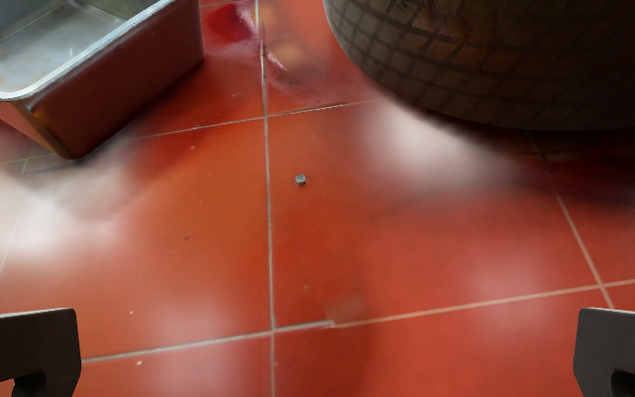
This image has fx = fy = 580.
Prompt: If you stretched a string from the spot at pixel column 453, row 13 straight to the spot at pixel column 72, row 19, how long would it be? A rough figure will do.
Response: approx. 0.64 m

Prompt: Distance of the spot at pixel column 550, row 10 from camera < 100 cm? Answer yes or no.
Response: yes

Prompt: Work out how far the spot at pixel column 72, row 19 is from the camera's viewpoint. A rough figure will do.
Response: approx. 0.92 m

